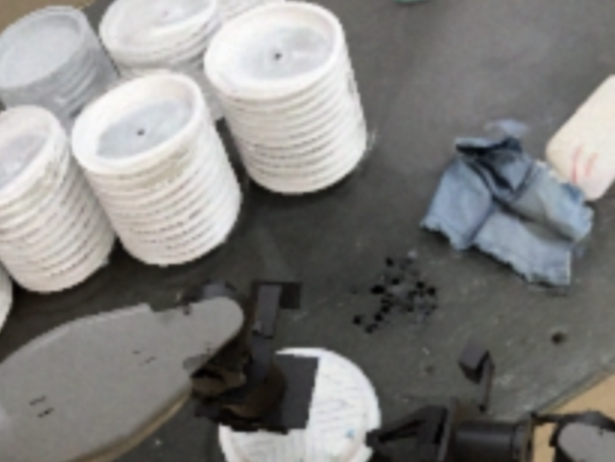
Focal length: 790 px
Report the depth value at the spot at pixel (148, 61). Approx. 985 mm.
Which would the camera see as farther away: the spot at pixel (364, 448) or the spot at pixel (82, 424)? The spot at pixel (364, 448).
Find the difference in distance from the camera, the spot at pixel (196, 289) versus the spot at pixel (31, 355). Approx. 77 mm.
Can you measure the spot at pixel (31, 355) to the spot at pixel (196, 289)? Approx. 131 mm.
